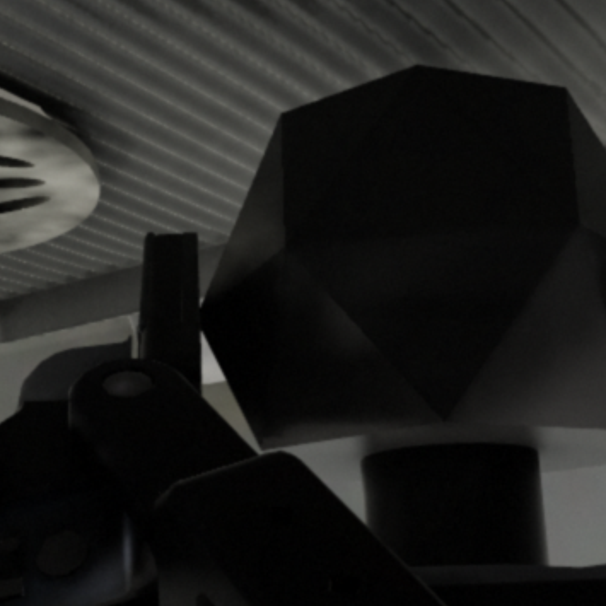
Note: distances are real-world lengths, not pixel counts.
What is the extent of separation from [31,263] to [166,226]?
0.039 m

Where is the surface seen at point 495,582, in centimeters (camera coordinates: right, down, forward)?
(1.5, 2.2, 10.1)

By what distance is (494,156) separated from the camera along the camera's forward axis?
142 mm

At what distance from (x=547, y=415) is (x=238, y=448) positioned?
43 millimetres

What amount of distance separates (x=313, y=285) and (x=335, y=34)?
59 mm

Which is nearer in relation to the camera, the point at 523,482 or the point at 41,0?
the point at 523,482

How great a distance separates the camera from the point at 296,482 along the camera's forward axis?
0.330 ft

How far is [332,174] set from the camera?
0.144m

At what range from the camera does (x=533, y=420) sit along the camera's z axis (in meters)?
0.139

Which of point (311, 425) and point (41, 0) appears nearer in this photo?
point (311, 425)

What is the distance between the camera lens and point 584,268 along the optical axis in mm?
137

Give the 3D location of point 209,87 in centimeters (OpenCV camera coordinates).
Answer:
(-1.5, -3.5, 19.9)

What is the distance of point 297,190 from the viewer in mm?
146

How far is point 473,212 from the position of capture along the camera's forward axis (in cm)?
13.8

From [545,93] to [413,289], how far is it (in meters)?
0.036

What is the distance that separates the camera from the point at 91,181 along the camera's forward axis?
8.47 inches

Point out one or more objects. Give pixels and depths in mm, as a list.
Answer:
- black faceted container [523, 280]: 135 mm
